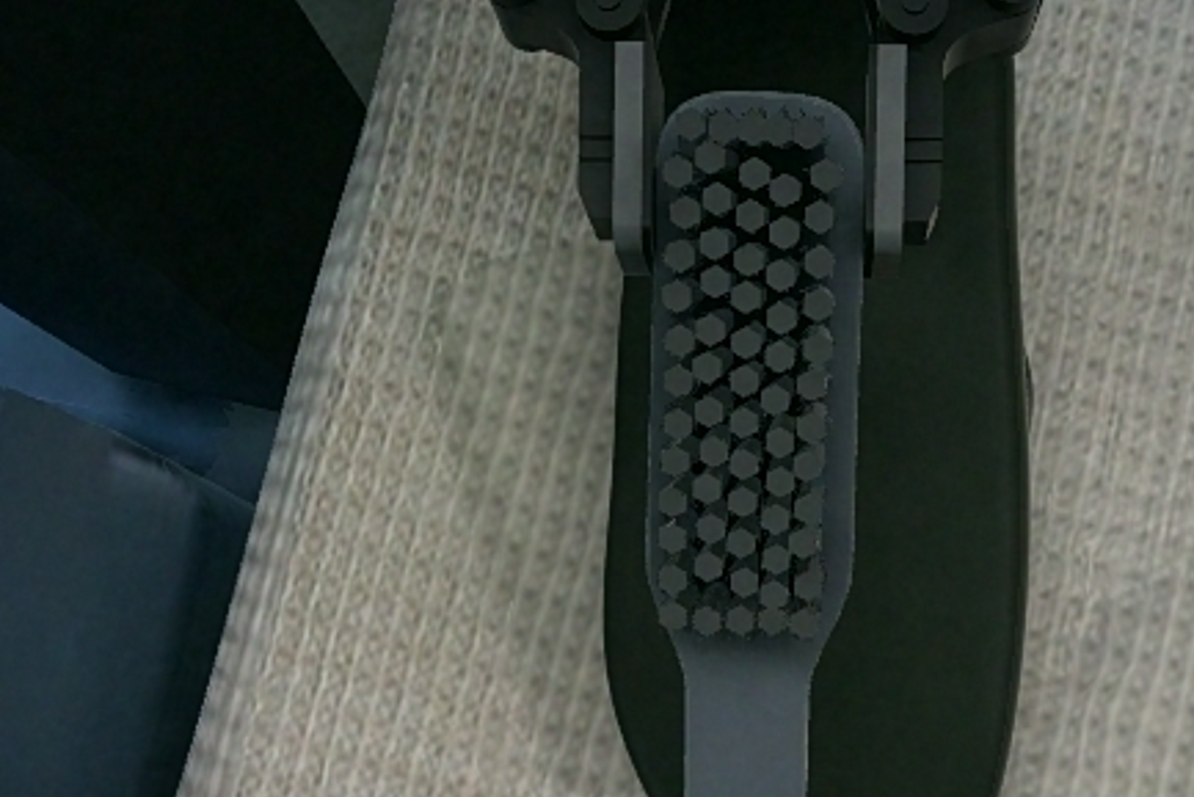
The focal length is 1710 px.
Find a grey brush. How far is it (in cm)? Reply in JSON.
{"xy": [729, 277], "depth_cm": 29.0}
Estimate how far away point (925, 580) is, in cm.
43.5
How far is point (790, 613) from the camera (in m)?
0.307
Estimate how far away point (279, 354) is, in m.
0.808
